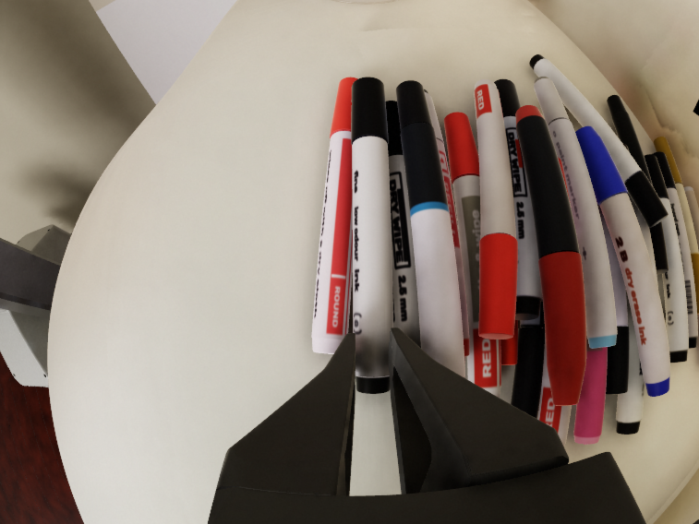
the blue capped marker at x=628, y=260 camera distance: 11.7 centimetres
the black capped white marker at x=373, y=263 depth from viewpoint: 12.3 centimetres
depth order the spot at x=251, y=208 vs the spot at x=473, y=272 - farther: The spot at x=251, y=208
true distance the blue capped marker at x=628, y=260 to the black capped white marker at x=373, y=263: 12.4 centimetres
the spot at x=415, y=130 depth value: 12.9 centimetres
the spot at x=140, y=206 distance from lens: 15.2 centimetres
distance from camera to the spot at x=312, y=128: 16.3 centimetres
